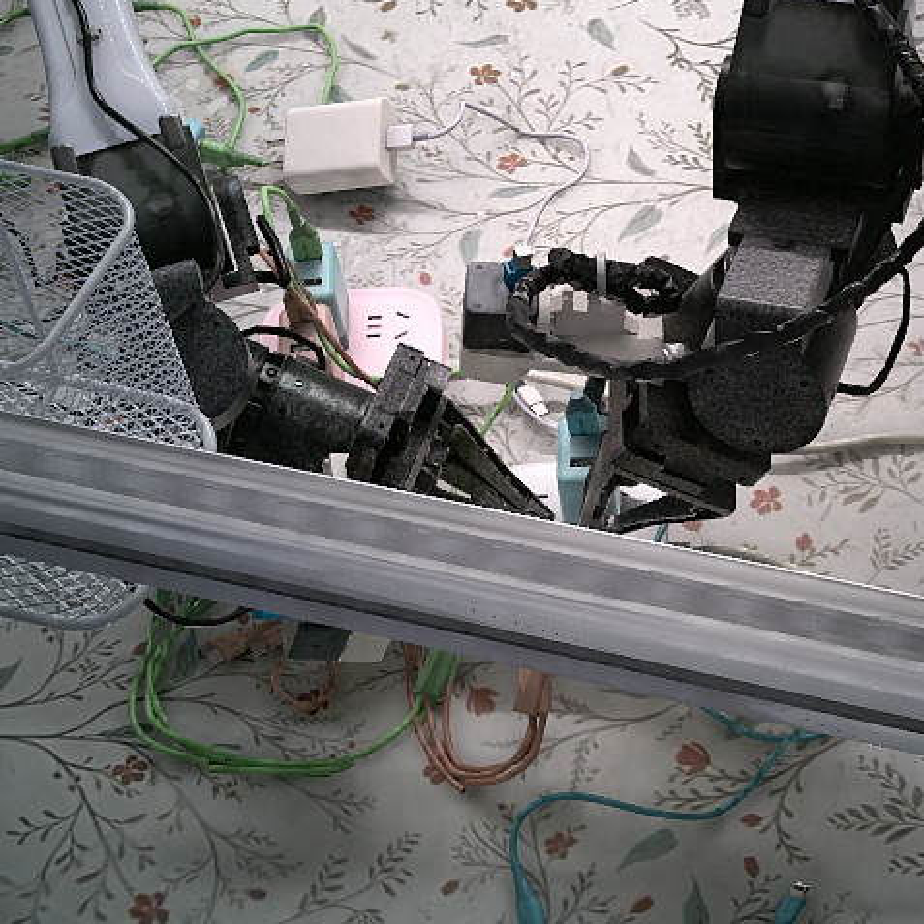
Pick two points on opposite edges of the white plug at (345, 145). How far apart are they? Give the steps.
Actual size ≈ 8.2 cm
Endpoints: (284, 152), (427, 136)
Size in pixels = √((427 − 284)² + (152 − 136)²) = 144 px
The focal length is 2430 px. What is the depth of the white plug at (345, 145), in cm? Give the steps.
Depth = focal length × actual size ÷ size in pixels = 2430 × 8.2 ÷ 144 = 138.4 cm
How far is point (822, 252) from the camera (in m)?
0.962
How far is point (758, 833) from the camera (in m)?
1.099
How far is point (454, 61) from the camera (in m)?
1.425
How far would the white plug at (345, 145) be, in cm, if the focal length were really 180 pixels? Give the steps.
Depth = focal length × actual size ÷ size in pixels = 180 × 8.2 ÷ 144 = 10.2 cm
